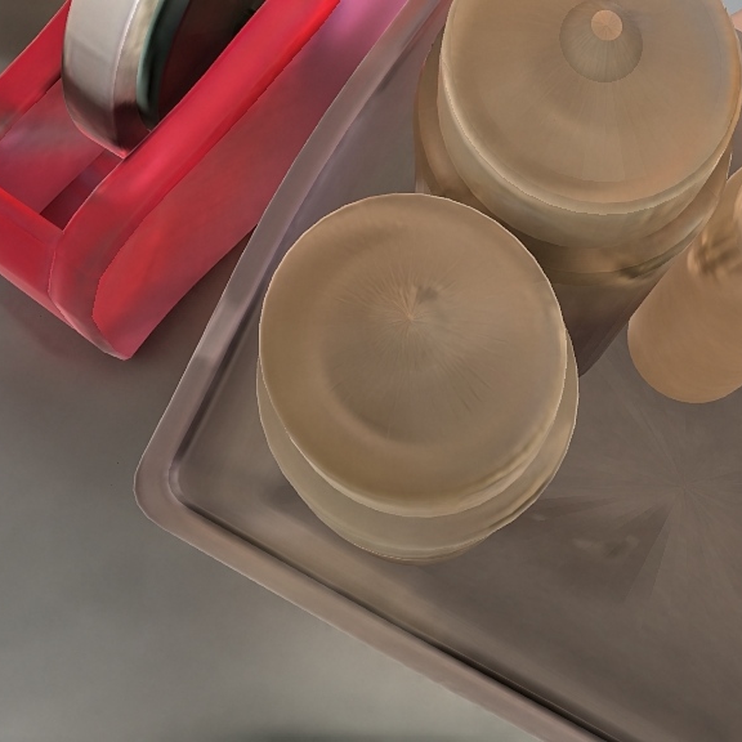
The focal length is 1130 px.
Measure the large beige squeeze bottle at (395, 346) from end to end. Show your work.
Actual size: about 6.5 cm
Endpoints: (312, 226), (514, 518)
Apparent size = sqrt((514 - 312)^2 + (518 - 226)^2) = 355 px
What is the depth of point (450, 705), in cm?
35.6
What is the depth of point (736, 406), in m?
0.370
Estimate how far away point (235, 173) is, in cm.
33.4
